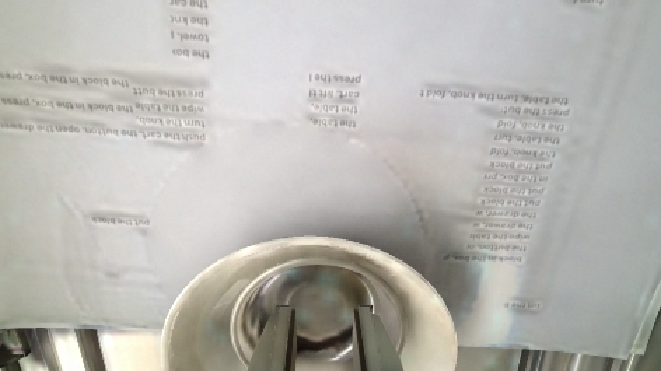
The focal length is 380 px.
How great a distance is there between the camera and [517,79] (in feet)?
0.428

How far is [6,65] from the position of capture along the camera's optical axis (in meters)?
0.125

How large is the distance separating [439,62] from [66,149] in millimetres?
134

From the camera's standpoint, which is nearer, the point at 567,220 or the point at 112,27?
the point at 112,27

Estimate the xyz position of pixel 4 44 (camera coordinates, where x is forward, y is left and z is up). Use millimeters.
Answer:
(123, 106, 46)

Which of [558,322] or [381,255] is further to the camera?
[558,322]

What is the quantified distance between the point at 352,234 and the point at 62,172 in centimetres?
11.0

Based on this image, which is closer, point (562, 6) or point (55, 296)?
point (562, 6)

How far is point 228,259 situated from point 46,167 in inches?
3.21

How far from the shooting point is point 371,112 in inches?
5.25

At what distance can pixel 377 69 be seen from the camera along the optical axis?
0.421 feet

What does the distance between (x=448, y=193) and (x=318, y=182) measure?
1.93 inches

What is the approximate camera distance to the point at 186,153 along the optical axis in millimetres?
137

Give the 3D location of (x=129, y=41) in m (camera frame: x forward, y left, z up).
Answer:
(0.123, 0.066, 0.047)

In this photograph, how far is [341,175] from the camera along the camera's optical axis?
14.1 centimetres

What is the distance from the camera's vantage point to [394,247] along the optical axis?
15.2 cm

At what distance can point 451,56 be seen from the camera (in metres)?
0.128
